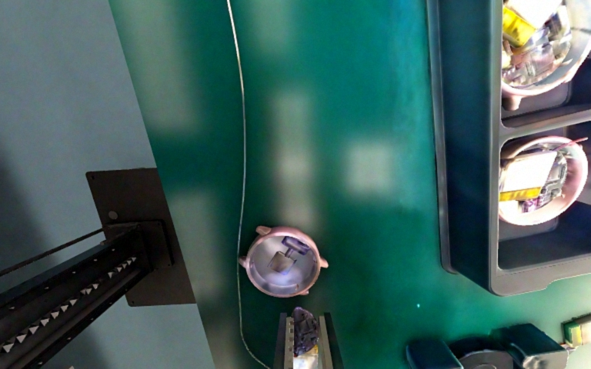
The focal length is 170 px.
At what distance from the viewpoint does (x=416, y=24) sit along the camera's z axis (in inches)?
3.20

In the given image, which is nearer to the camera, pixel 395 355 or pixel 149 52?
pixel 149 52

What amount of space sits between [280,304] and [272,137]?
0.356ft

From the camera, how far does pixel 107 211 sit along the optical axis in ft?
1.80

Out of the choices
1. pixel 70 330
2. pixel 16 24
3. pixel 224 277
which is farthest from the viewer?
pixel 16 24

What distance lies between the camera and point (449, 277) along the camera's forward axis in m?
0.11

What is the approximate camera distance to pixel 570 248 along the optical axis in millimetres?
88

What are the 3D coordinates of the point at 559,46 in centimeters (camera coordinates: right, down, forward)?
(11.4, -6.0, 7.4)

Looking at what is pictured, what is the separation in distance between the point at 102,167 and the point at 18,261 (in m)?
0.79

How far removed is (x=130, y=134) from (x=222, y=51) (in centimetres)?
105.2

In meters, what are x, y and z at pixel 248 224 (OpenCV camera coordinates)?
(-0.028, 0.024, 0.103)

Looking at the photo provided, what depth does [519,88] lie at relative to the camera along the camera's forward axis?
0.08 metres

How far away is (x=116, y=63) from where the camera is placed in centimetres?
74.6

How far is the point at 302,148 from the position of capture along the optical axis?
0.307 ft

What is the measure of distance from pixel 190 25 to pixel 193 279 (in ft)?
0.46

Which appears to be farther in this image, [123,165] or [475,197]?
[123,165]

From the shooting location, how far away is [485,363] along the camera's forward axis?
11.6 cm
